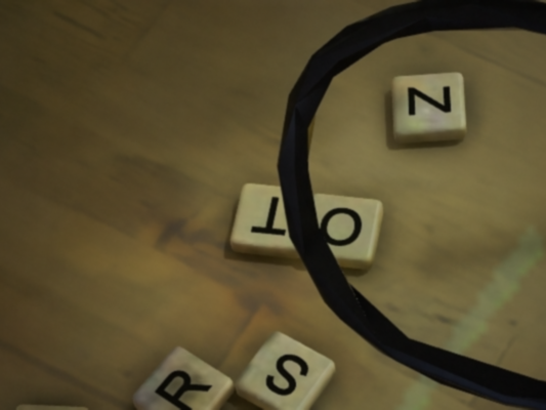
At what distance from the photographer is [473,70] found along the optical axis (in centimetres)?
71.7

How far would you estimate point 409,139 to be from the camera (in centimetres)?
70.4

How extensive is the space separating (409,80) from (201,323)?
8.8 centimetres

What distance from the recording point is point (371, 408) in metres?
0.666

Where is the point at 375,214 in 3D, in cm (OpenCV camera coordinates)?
(2.7, 0.3, 68.9)

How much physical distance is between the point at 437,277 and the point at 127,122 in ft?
0.323

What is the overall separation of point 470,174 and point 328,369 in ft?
0.230

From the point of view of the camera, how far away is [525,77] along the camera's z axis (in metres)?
0.714

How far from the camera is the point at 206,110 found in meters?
0.719

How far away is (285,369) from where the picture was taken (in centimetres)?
66.8

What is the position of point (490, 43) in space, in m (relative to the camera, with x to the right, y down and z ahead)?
(0.059, -0.044, 0.721)

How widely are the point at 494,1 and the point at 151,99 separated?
0.958 feet

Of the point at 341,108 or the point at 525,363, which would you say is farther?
the point at 341,108

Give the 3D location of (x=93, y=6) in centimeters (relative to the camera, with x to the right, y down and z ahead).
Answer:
(-5.0, -5.5, 74.2)

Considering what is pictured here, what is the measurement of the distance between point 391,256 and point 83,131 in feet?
0.308

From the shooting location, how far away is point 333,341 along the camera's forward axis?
0.677m

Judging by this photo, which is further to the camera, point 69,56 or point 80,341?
point 69,56

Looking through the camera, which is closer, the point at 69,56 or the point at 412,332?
the point at 412,332

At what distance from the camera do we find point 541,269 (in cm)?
68.2

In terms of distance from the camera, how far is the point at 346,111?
0.714 m

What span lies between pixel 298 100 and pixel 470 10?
3.8 cm
